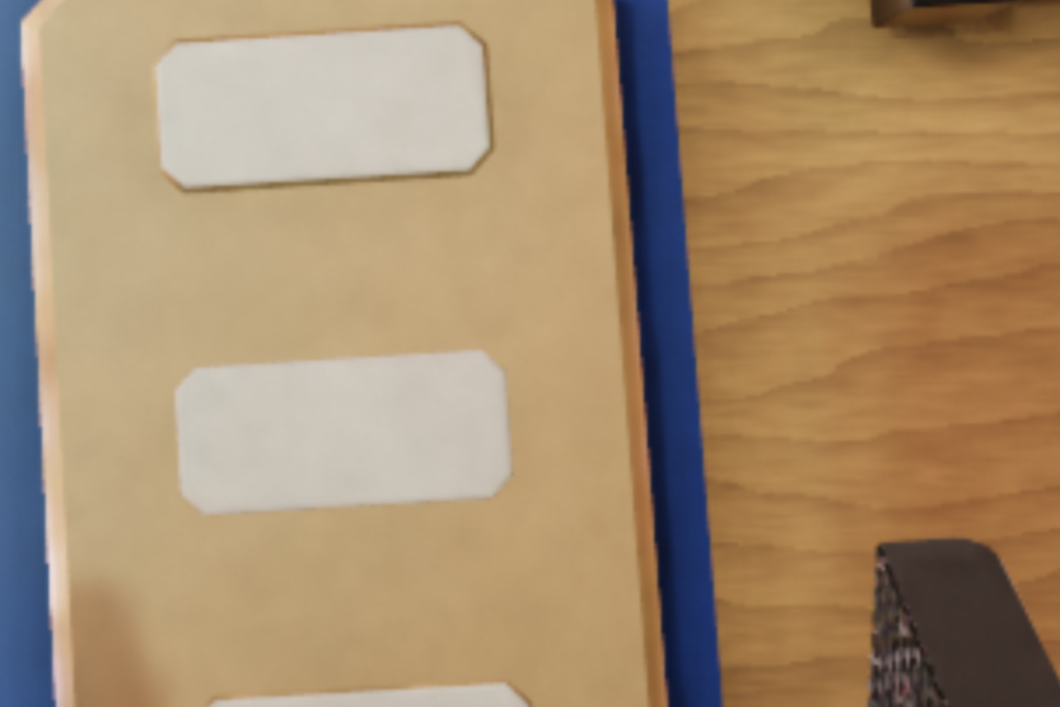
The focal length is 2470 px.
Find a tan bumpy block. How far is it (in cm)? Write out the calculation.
Position in the image: (334, 614)
Endpoints: (45, 506), (650, 475)
Size in the image = √((650 - 45)² + (506 - 475)²) = 606 px
Real size ≈ 5.5 cm
Distance from the camera = focal length · real size / size in the image = 2470 · 5.5 / 606 = 22.4 cm
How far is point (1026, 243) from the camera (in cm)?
24.3
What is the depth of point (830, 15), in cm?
24.6
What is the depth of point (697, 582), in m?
0.241
